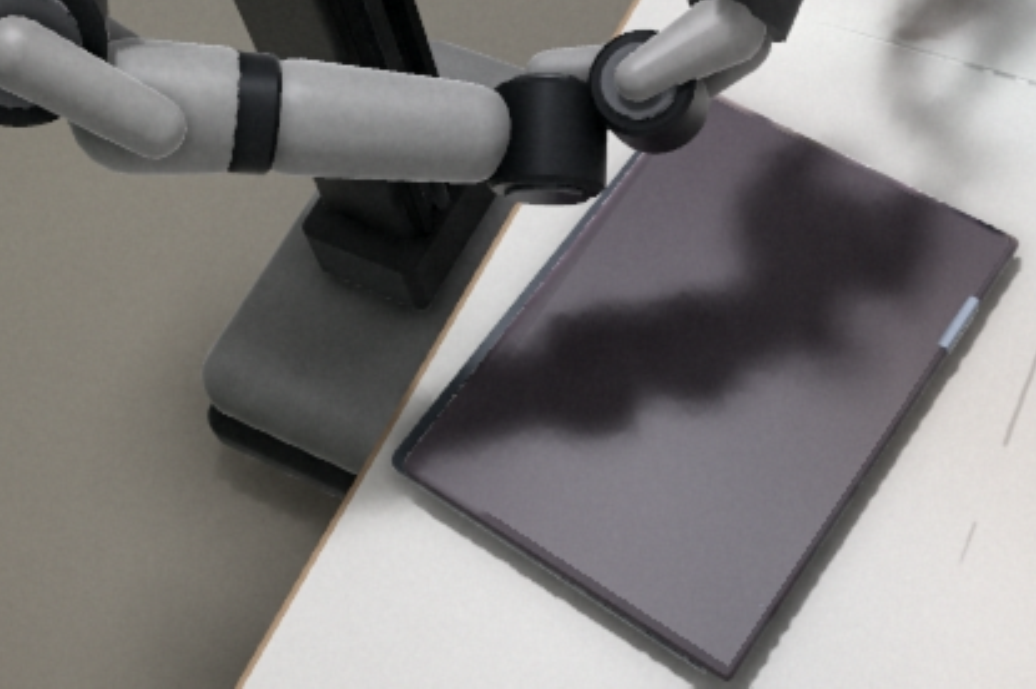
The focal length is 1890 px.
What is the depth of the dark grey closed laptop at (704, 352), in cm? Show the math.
Real span ≈ 23.8 cm
Edges: (554, 252), (873, 466)
Apparent span = sqrt((873 - 554)^2 + (466 - 252)^2) = 384 px
Depth = focal length * real span / apparent span = 1890 * 23.8 / 384 = 117.1 cm
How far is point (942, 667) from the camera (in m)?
1.028
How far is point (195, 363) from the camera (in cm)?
210.8
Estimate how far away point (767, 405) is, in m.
1.106
